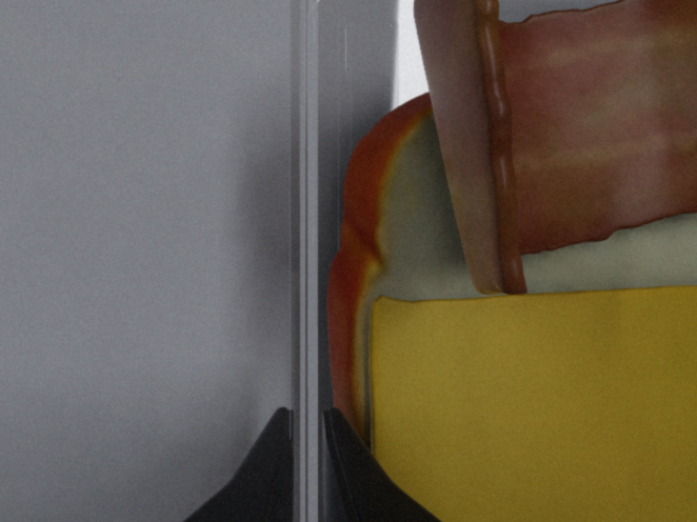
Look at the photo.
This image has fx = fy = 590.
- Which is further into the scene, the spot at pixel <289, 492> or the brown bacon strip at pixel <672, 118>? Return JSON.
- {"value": "brown bacon strip at pixel <672, 118>"}
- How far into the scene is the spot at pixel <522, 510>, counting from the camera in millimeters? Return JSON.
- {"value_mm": 113}
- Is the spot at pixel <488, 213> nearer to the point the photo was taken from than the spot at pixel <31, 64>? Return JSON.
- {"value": true}
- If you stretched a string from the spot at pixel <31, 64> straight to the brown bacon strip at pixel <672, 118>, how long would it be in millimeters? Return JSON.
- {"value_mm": 131}
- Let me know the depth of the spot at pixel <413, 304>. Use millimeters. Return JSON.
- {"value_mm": 109}
